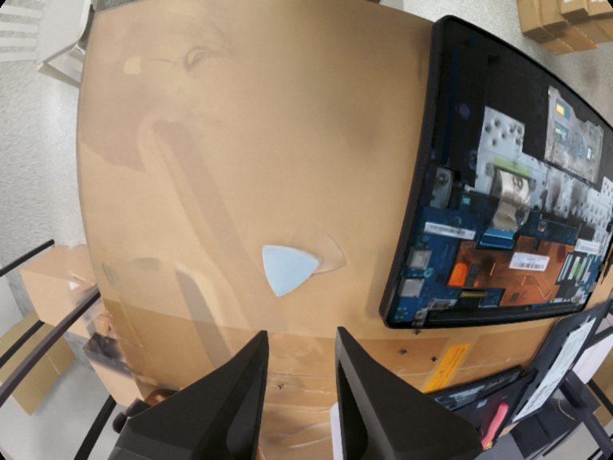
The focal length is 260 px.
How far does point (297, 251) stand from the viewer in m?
0.158

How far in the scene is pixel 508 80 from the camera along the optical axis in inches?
4.34

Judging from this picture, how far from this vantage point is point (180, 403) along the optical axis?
0.158ft

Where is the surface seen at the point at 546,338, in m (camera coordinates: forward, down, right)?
(0.200, 0.131, 0.290)

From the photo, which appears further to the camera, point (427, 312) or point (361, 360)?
point (427, 312)

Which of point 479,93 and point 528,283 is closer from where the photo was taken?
point 479,93

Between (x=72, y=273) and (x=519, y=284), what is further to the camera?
(x=72, y=273)

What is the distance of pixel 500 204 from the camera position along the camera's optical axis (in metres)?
0.130

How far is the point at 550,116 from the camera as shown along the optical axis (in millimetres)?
114

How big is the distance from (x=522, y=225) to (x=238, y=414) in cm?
19.6

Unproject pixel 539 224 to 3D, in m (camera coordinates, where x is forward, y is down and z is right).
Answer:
(0.139, -0.004, 0.173)

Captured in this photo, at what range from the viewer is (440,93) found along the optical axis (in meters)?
0.117

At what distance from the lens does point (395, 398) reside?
5.0 cm

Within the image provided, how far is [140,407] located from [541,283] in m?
0.362

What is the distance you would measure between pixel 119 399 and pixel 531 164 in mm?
1321

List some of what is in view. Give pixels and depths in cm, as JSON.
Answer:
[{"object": "white plastic chair", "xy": [72, 57], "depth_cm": 60.8}, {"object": "open black laptop", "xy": [499, 204], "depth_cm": 13.0}, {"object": "light blue triangular pick", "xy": [279, 262], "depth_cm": 16.0}]

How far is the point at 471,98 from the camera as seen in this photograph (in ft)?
0.362

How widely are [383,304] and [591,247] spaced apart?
0.801 ft
